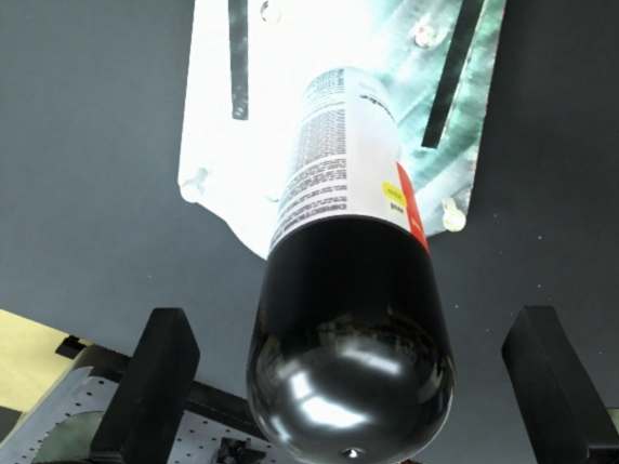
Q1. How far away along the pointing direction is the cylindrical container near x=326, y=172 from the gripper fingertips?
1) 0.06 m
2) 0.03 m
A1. 2

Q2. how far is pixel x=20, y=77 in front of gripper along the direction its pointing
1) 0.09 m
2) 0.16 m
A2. 2

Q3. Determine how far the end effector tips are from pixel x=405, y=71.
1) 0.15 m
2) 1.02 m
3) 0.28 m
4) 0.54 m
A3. 1

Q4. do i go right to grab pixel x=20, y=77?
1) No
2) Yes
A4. 1

